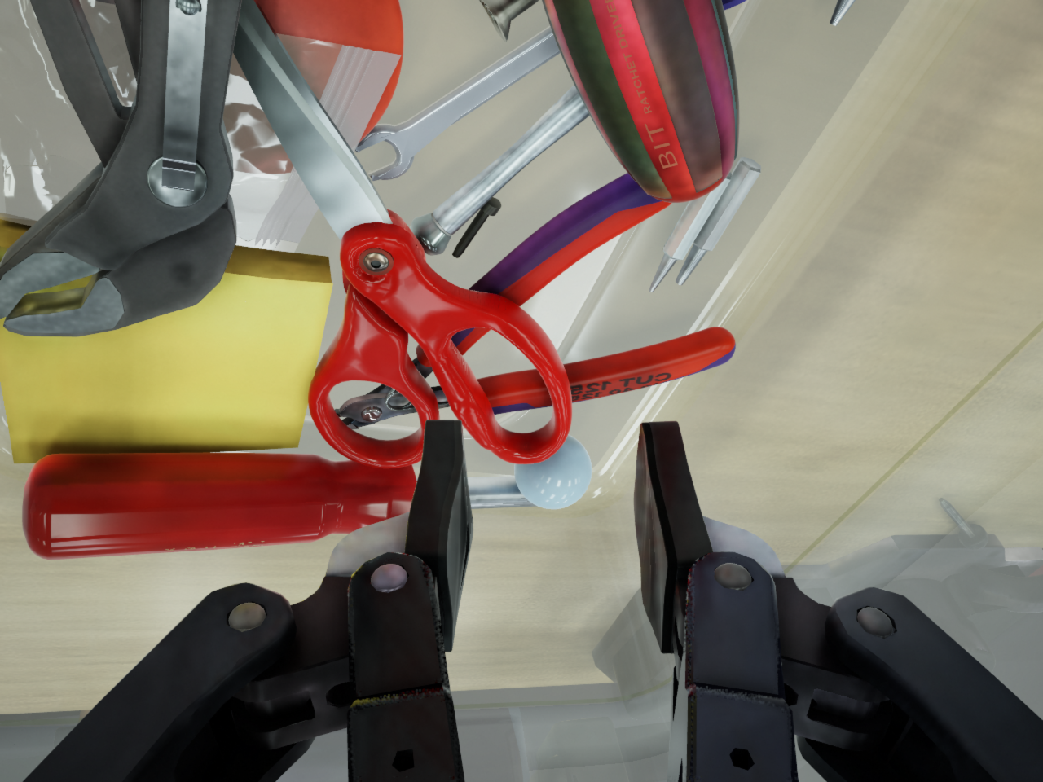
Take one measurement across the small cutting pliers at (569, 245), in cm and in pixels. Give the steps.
True size ≈ 1.3 cm
Edges: (551, 219), (579, 260)
Size in pixels = √((579 − 551)² + (260 − 219)²) = 50 px
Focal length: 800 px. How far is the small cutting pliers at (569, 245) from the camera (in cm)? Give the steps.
Depth = focal length × true size ÷ size in pixels = 800 × 1.3 ÷ 50 = 20.8 cm
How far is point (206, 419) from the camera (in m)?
0.227
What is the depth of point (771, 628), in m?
0.104
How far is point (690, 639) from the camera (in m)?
0.104
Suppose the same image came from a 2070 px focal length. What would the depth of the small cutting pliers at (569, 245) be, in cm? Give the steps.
Depth = focal length × true size ÷ size in pixels = 2070 × 1.3 ÷ 50 = 53.8 cm
